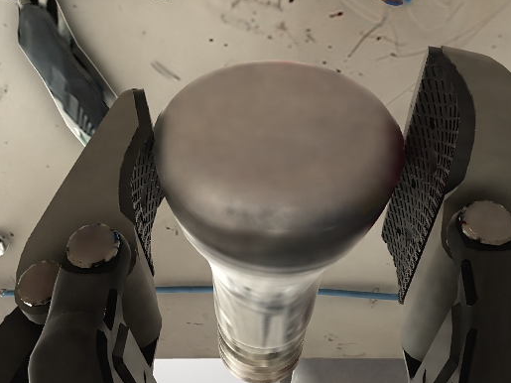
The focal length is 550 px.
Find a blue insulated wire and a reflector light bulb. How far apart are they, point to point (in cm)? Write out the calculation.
Blue insulated wire: at (364, 295), depth ≈ 30.8 cm
Reflector light bulb: at (300, 139), depth ≈ 10.9 cm
Difference in the image plane ≈ 8.9 cm
Depth difference = 30.8 - 10.9 = 19.9 cm
Total distance = sqrt(difference in the image plane^2 + depth difference^2) = sqrt(8.9^2 + 19.9^2) = 21.8 cm
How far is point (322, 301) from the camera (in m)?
0.321
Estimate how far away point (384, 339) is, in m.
0.336
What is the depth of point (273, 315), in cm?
14.1
